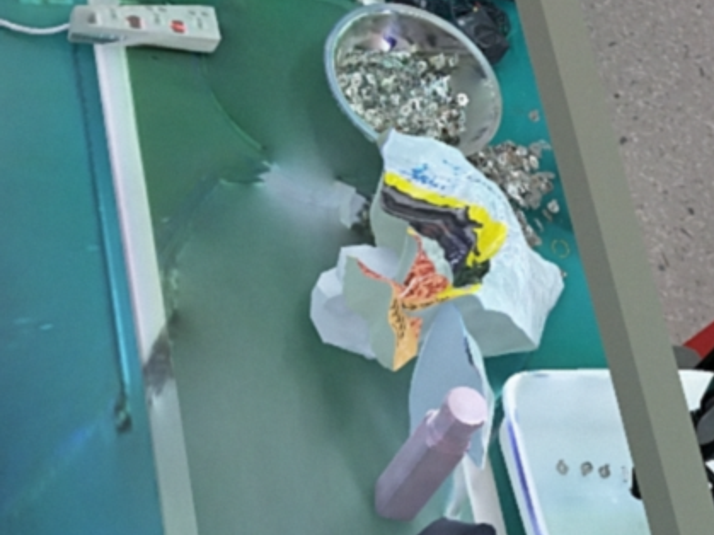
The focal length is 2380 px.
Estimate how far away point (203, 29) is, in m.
3.31
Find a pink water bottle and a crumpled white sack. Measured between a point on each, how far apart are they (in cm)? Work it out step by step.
Pink water bottle: pixel (414, 471), depth ≈ 295.4 cm
Crumpled white sack: pixel (443, 196), depth ≈ 323.5 cm
Offset across the image ≈ 34.8 cm
Depth offset = 323.5 − 295.4 = 28.1 cm
Total distance = √(offset across the image² + depth offset²) = √(34.8² + 28.1²) = 44.7 cm
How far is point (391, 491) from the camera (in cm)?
300.2
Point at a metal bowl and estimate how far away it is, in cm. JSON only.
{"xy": [396, 38], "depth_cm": 346.2}
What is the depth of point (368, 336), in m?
3.12
